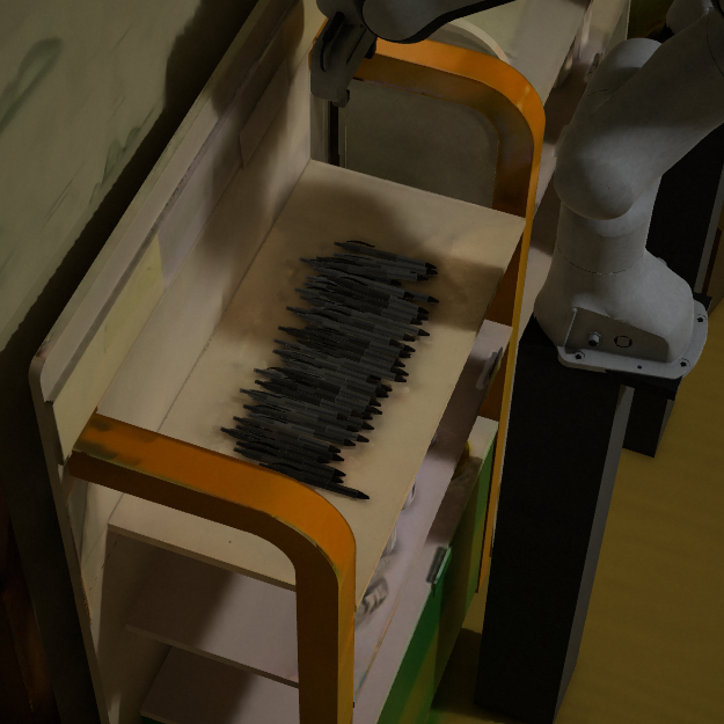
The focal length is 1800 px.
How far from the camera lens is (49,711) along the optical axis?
2.316 m

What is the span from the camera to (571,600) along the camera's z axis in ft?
8.934

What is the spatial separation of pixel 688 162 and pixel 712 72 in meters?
0.937

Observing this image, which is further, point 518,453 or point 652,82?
point 518,453

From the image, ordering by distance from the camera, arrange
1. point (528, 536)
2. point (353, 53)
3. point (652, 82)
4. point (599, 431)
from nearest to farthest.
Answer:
point (652, 82), point (353, 53), point (599, 431), point (528, 536)

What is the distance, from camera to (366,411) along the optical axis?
222.9 cm

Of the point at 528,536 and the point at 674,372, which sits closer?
the point at 674,372

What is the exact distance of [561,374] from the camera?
233.9cm

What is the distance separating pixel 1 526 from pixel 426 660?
103.7 cm

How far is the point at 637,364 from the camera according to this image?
2.275m

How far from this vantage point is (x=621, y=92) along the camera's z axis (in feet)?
6.517

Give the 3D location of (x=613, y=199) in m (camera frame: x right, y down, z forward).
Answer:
(0.279, -0.180, 1.995)

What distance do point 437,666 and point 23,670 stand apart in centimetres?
97.6

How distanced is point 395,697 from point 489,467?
1.457 feet

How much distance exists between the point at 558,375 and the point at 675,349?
164 millimetres

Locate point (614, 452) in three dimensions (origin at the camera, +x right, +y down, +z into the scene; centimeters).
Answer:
(35.6, 12.7, 253.3)

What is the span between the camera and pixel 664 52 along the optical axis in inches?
77.06

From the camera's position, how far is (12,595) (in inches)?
81.65

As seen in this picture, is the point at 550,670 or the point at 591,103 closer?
the point at 591,103

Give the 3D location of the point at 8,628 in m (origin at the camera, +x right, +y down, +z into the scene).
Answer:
(-0.412, 0.311, 2.099)

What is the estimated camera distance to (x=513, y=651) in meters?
2.899

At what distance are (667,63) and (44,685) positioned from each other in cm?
108.3

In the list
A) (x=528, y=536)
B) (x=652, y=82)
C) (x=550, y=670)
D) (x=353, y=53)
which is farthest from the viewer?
(x=550, y=670)
